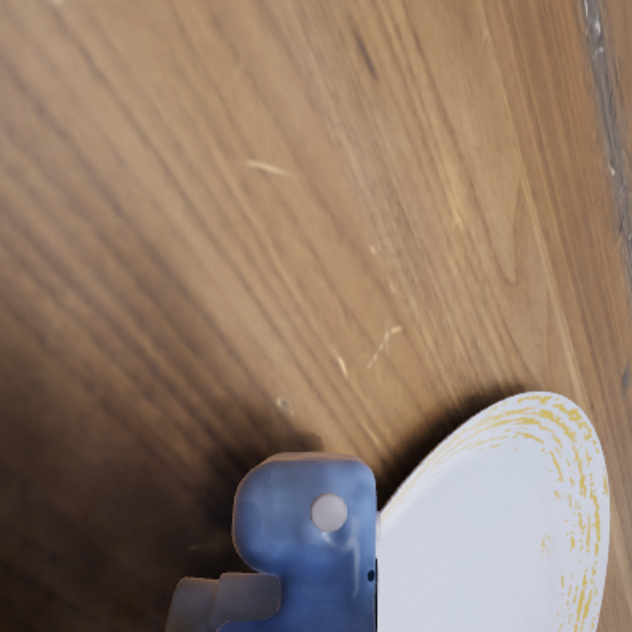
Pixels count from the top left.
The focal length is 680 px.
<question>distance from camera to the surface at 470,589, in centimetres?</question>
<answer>28.1</answer>
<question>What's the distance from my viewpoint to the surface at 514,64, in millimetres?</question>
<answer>242</answer>
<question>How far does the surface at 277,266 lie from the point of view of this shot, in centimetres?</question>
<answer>17.7</answer>
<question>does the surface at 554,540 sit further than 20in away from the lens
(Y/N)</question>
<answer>N</answer>
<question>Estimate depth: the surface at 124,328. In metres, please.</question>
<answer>0.149</answer>
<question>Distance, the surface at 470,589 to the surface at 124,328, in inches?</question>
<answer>8.0</answer>
